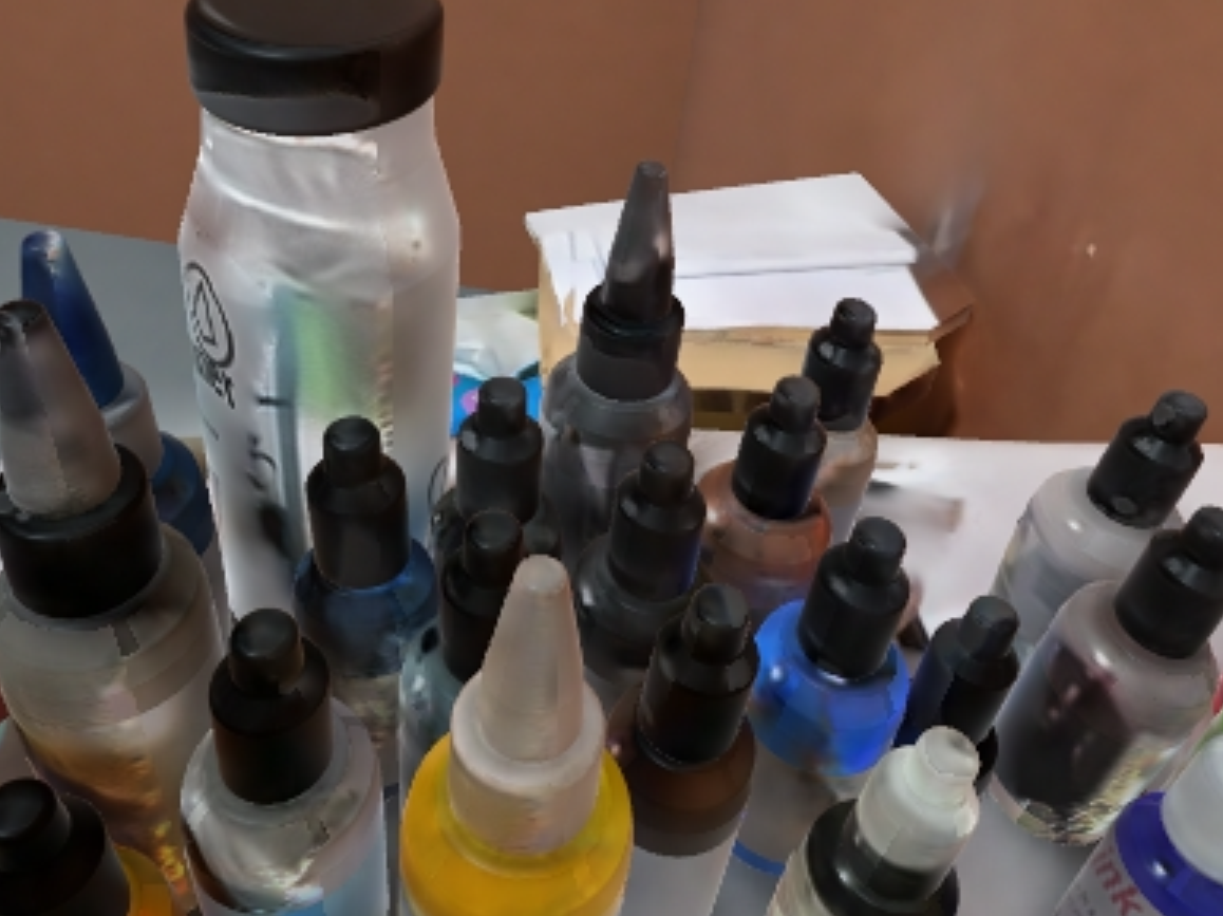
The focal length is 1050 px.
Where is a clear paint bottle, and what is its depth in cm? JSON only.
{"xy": [283, 882], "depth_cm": 16.0}
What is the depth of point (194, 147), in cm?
156.1
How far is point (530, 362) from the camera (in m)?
0.74
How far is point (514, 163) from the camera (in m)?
1.53
